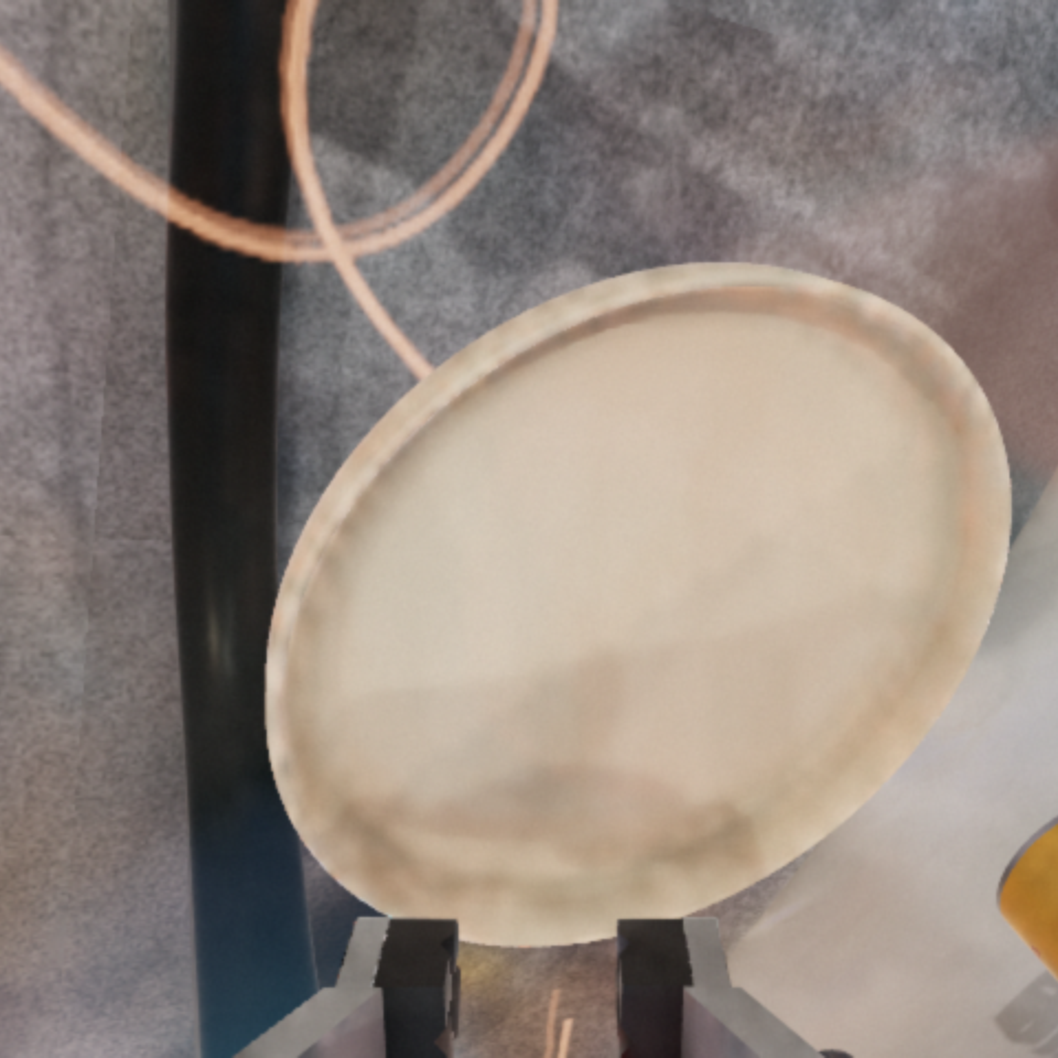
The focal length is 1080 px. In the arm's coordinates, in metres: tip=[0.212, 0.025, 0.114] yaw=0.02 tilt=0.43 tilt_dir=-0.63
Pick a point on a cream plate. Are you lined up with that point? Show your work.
Cream plate: at (618, 706)
Spot straight below the gripper: (390, 583)
Error right in the image ≈ 0.057 m
Error up in the image ≈ -0.053 m
Image right, in the arm's axes = (cos(yaw), sin(yaw)) = (cos(0.02), sin(0.02)) = (1.000, 0.020)
Image up, in the arm's axes = (-sin(yaw), cos(yaw)) = (-0.020, 1.000)
Move = error right × image right + error up × image up = 0.057 × (1.000, 0.020) + (-0.053) × (-0.020, 1.000) = (0.058, -0.052) m
Goal = tip + move = (0.212, 0.025) + (0.058, -0.052) = (0.270, -0.027) m
Distance to move = √(0.058² + (-0.052)²) = 0.078 m
Lined up (within 0.02 m)? 0.078 ≥ 0.02, so no
